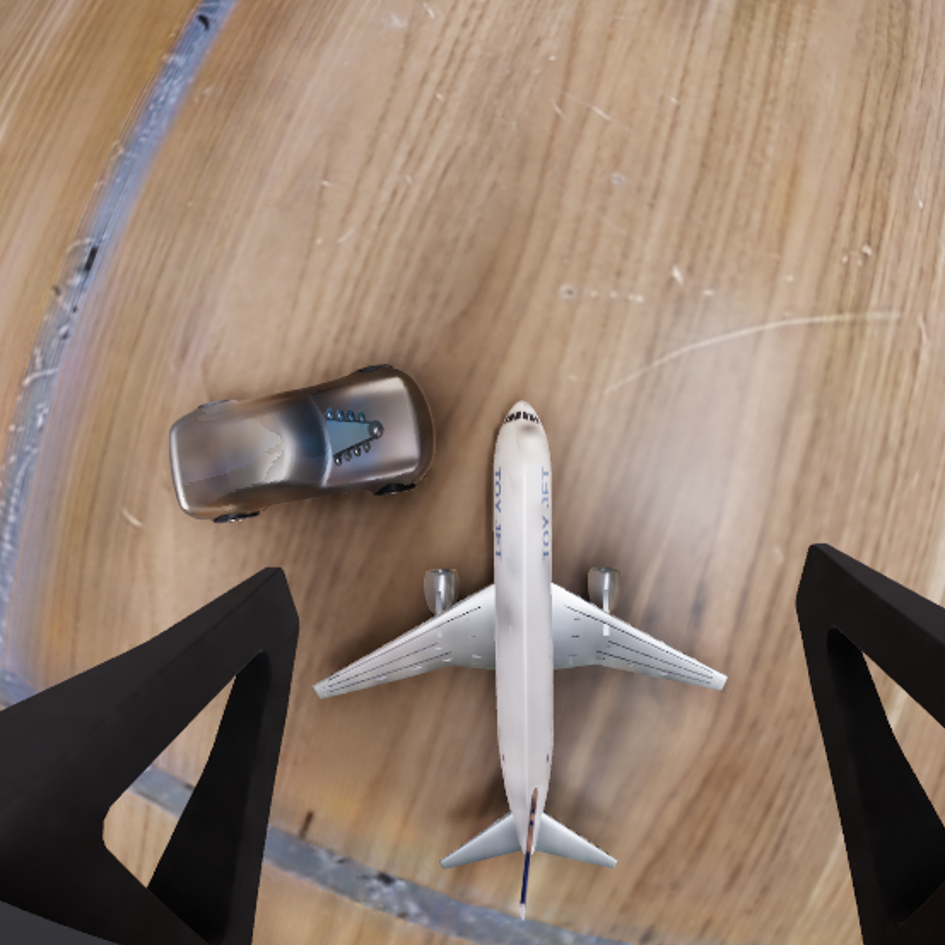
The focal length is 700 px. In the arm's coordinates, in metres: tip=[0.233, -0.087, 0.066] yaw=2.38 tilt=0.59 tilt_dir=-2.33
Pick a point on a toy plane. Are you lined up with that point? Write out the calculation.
Toy plane: at (525, 633)
Going straight down, the gripper lands at: (547, 540)
Offset right in the picture ≈ -0.007 m
Offset up in the picture ≈ -0.026 m
Picture right, in the arm's axes = (cos(yaw), sin(yaw)) = (cos(2.38), sin(2.38)) = (-0.724, 0.690)
Picture up, in the arm's axes = (-sin(yaw), cos(yaw)) = (-0.690, -0.724)
Move = offset right × picture right + offset up × picture up = -0.007 × (-0.724, 0.690) + (-0.026) × (-0.690, -0.724) = (0.023, 0.014) m
New position = tip + move = (0.233, -0.087) + (0.023, 0.014) = (0.256, -0.073) m
Length of the move = √(0.023² + 0.014²) = 0.027 m
Lined up (within 0.02 m)? 0.027 ≥ 0.02, so no
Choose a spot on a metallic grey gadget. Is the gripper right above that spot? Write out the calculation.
Metallic grey gadget: at (296, 448)
Going straight down, the gripper lands at: (547, 540)
Offset right in the picture ≈ -0.076 m
Offset up in the picture ≈ 0.029 m
Picture right, in the arm's axes = (cos(yaw), sin(yaw)) = (cos(2.38), sin(2.38)) = (-0.724, 0.690)
Picture up, in the arm's axes = (-sin(yaw), cos(yaw)) = (-0.690, -0.724)
Move = offset right × picture right + offset up × picture up = -0.076 × (-0.724, 0.690) + 0.029 × (-0.690, -0.724) = (0.035, -0.073) m
New position = tip + move = (0.233, -0.087) + (0.035, -0.073) = (0.268, -0.160) m
Length of the move = √(0.035² + (-0.073)²) = 0.081 m
Lined up (within 0.02 m)? 0.081 ≥ 0.02, so no
